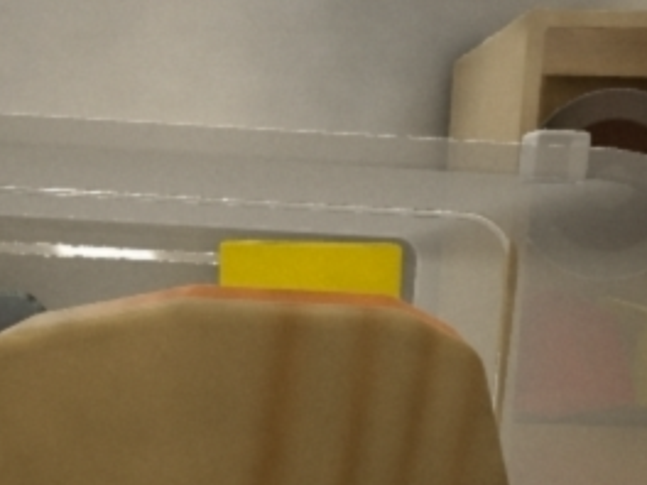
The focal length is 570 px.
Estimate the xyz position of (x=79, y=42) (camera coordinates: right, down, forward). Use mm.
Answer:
(-82, -66, 193)

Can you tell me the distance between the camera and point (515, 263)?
14.1 cm

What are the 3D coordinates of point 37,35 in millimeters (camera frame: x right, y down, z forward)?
(-96, -69, 192)

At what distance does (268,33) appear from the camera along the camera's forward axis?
0.196 meters

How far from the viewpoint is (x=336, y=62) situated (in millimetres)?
198

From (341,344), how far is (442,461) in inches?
0.59

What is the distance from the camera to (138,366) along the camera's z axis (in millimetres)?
51

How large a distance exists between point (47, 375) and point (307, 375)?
0.024 meters

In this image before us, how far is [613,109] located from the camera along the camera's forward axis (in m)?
0.155

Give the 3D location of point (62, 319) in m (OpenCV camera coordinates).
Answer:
(-0.025, 0.007, 0.052)

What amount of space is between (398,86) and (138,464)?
17.0cm

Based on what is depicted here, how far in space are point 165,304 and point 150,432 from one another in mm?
12

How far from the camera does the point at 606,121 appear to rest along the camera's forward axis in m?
0.155

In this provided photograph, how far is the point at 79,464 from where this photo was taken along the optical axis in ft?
0.169

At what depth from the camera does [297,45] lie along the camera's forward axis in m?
0.197

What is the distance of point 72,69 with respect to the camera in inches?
7.63
